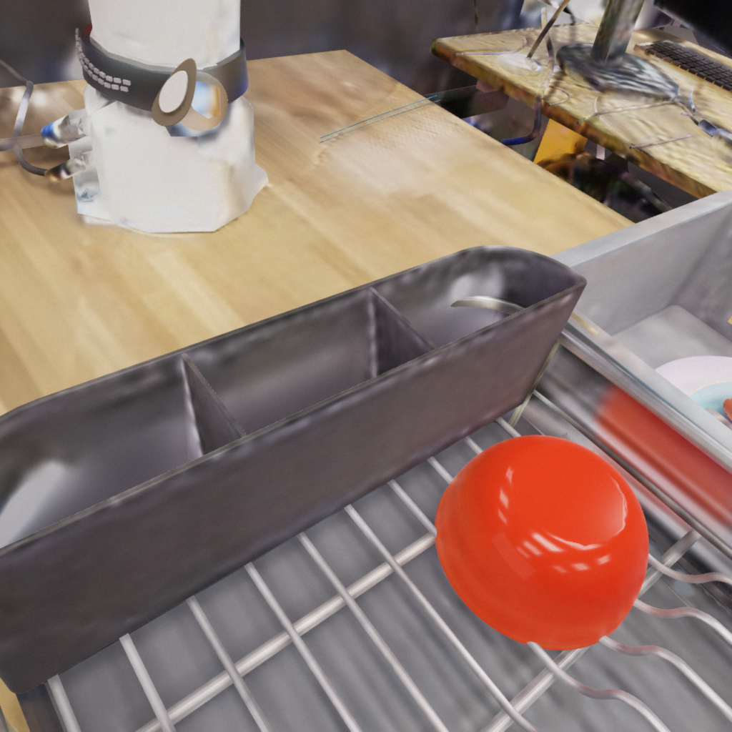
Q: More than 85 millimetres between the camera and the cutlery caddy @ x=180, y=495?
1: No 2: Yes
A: 2
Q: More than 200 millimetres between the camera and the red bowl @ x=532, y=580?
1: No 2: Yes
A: 2
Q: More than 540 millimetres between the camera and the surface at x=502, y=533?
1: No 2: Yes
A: 1
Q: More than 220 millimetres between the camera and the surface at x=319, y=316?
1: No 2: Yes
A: 2
